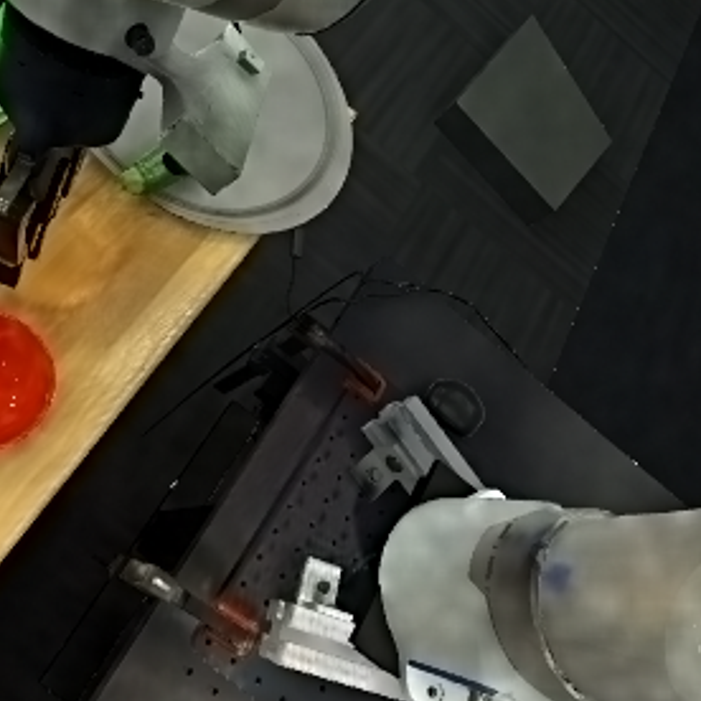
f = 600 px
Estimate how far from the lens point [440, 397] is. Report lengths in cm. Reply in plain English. From where the picture was taken, point [440, 397] is about 62.5 cm away.
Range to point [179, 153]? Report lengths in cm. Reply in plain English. The distance from the camera to point [179, 153] is 26.0 cm.
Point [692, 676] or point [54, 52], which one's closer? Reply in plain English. Of point [54, 52] and point [692, 676], the shallower in depth is point [54, 52].
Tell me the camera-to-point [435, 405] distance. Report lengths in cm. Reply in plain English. Looking through the camera, point [435, 405] is about 62.2 cm away.
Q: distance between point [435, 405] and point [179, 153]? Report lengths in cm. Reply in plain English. The segment joining point [435, 405] and point [179, 153] has a length of 41.7 cm.
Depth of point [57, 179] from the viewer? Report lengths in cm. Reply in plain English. Point [57, 179] is at a depth of 30.7 cm.
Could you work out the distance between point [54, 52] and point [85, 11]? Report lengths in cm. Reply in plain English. Measured point to point, point [54, 52] and point [85, 11] are 2.9 cm apart.
